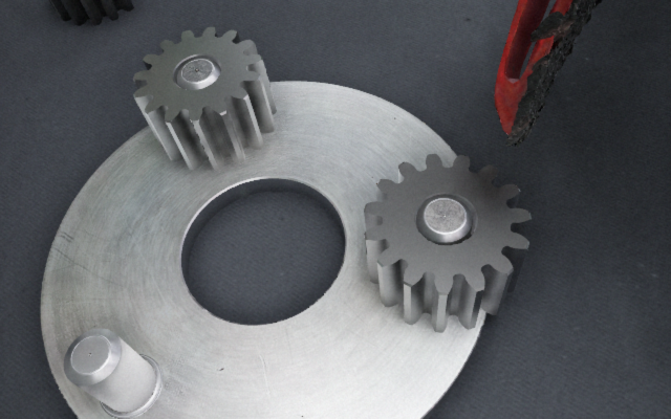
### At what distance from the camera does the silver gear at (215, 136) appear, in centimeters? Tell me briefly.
Its depth is about 19.6 cm.

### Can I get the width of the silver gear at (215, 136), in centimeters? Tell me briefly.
4.1 cm

